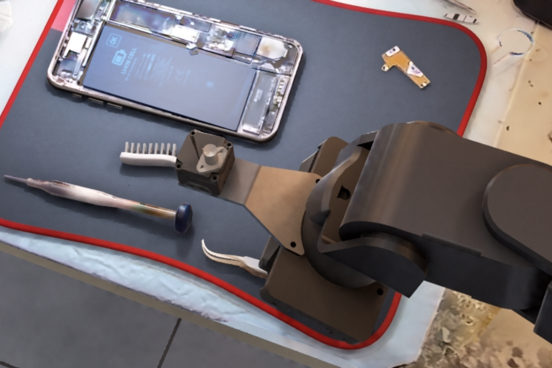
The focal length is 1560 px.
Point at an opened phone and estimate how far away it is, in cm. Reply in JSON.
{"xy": [225, 94], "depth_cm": 100.7}
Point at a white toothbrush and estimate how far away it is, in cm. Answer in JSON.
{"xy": [154, 157], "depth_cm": 98.6}
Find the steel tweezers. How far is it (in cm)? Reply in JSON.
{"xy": [249, 264], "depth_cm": 95.9}
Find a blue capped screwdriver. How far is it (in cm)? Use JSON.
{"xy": [184, 215], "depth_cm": 96.2}
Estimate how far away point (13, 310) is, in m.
1.734
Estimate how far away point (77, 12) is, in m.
1.039
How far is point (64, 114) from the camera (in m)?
1.013
